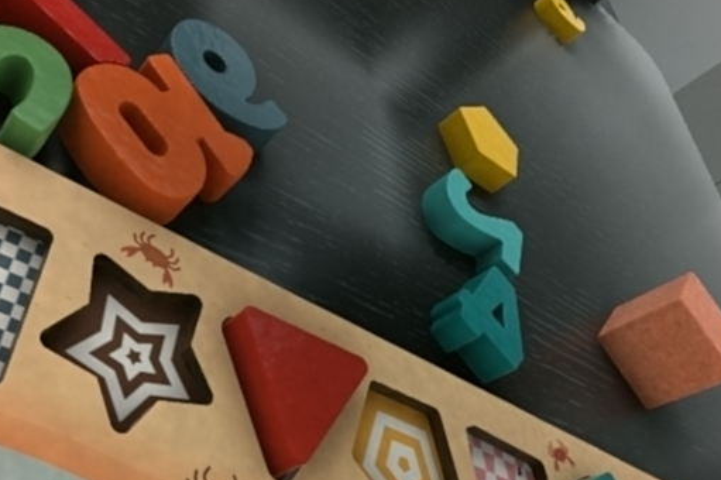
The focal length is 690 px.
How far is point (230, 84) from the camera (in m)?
0.183
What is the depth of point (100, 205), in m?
0.144
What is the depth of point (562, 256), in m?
0.296
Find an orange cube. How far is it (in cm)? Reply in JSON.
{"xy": [642, 332], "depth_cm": 26.7}
